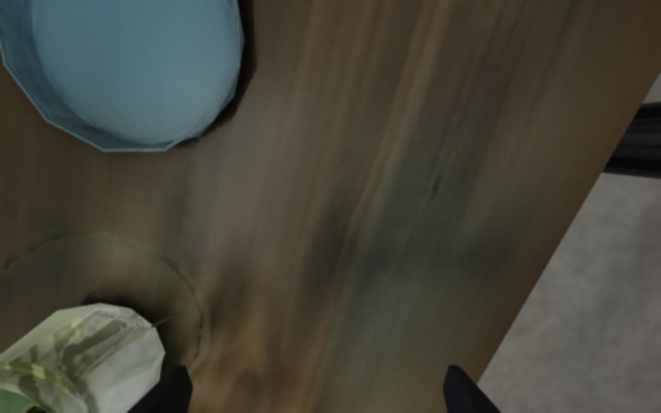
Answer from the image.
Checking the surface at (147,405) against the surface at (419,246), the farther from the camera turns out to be the surface at (419,246).
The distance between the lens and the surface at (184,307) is 230 millimeters.
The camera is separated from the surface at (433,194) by 214 millimeters.
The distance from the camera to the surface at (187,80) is 193 millimeters.
